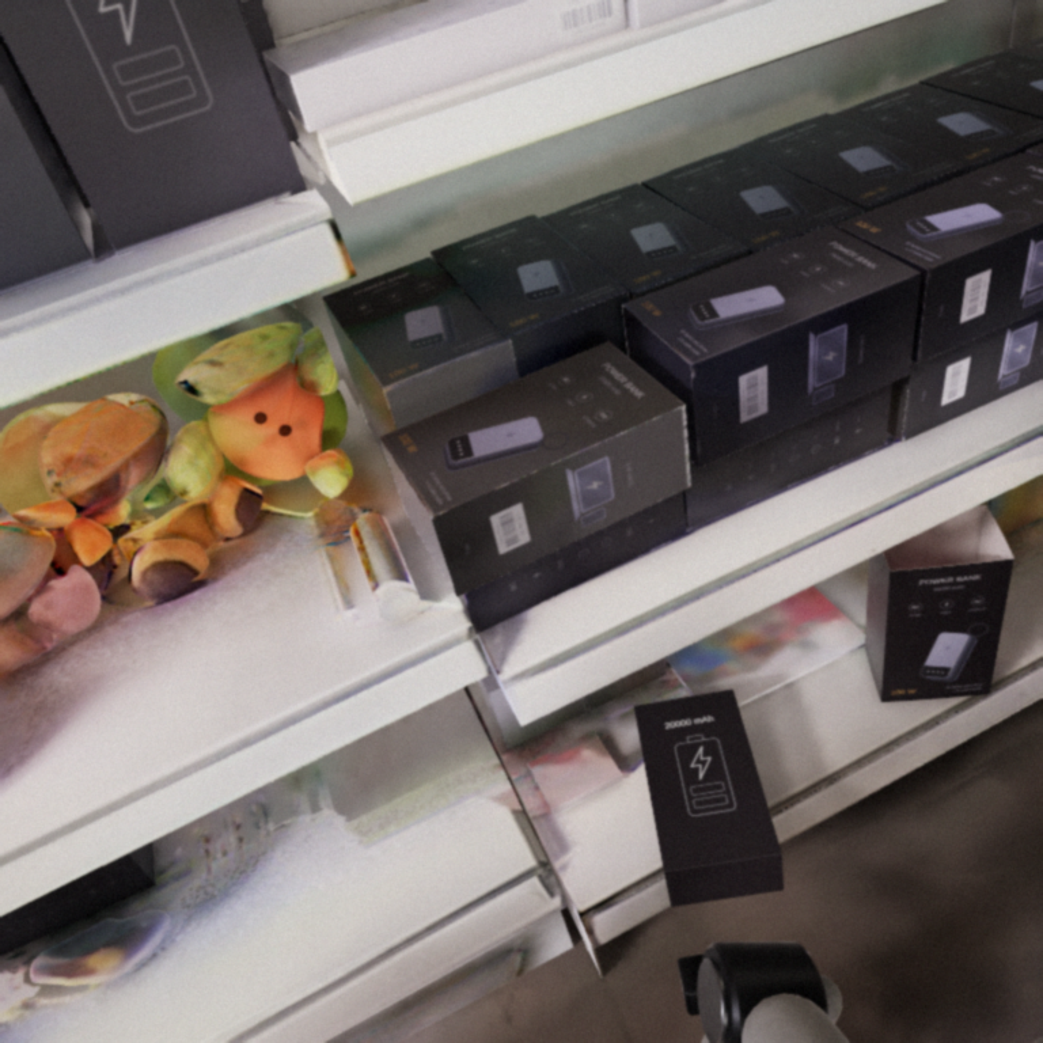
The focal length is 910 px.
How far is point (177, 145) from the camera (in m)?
0.426
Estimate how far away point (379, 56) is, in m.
0.439
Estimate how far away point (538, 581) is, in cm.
65.5
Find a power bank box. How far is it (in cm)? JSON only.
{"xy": [830, 292], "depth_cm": 62.2}
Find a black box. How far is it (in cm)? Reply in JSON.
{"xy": [702, 865], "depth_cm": 74.3}
